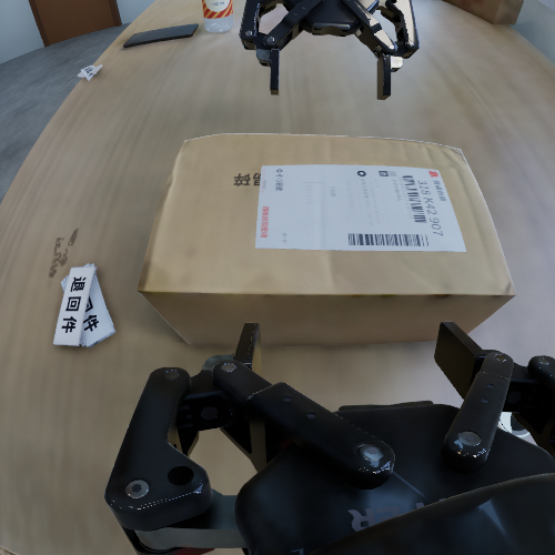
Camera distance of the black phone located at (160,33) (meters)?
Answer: 0.602 meters, roughly.
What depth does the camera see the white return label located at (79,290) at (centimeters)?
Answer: Roughly 29.4 centimeters.
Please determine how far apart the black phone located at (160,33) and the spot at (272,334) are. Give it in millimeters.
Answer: Roughly 728 millimeters.
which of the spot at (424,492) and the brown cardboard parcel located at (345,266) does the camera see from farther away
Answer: It would be the brown cardboard parcel located at (345,266).
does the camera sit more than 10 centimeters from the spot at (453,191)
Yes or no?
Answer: Yes
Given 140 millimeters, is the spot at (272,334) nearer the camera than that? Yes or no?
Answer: No
